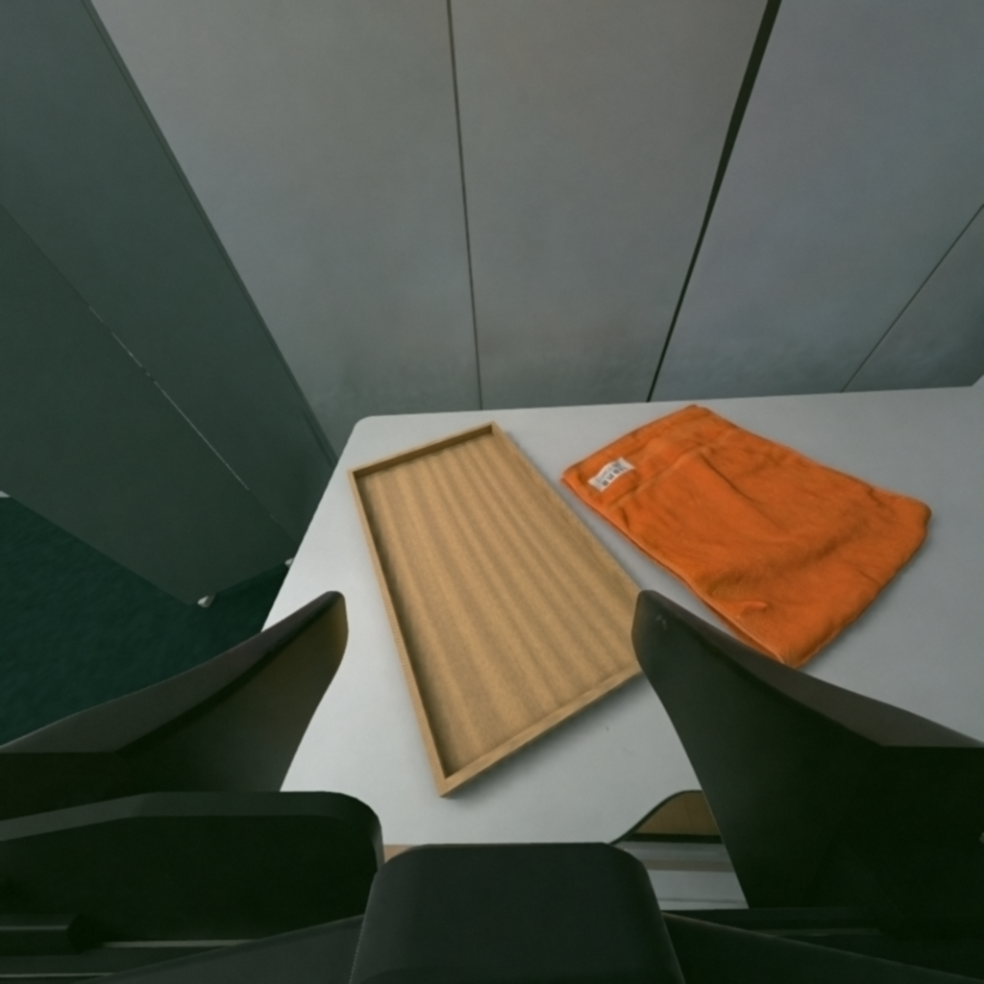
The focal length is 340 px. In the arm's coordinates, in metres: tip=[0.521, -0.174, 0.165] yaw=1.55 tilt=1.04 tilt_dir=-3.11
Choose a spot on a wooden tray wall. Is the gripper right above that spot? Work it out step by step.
Wooden tray wall: pixel (434, 766)
Spot straight below the gripper: (508, 735)
Gap right in the image ≈ -0.062 m
Gap up in the image ≈ -0.022 m
Image right, in the arm's axes = (cos(yaw), sin(yaw)) = (cos(1.55), sin(1.55)) = (0.021, 1.000)
Image up, in the arm's axes = (-sin(yaw), cos(yaw)) = (-1.000, 0.021)
Move = gap right * image right + gap up * image up = -0.062 * (0.021, 1.000) + (-0.022) * (-1.000, 0.021) = (0.021, -0.062) m
Goal = tip + move = (0.521, -0.174) + (0.021, -0.062) = (0.542, -0.236) m
Length of the move = sqrt(0.021^2 + (-0.062)^2) = 0.065 m
Lined up (within 0.02 m)? 0.065 >= 0.02, so no
